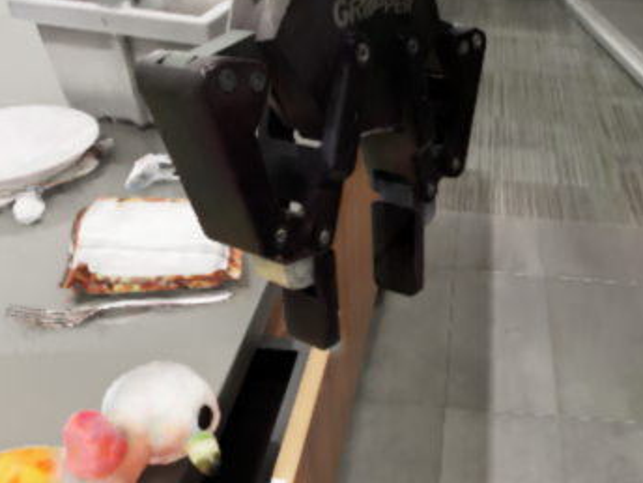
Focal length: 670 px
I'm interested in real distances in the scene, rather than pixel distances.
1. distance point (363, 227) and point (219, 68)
about 1.404 m
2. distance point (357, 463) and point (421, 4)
about 1.503 m
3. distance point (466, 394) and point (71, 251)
about 1.262 m
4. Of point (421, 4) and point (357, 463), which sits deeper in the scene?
point (357, 463)
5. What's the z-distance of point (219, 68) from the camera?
about 0.174 m
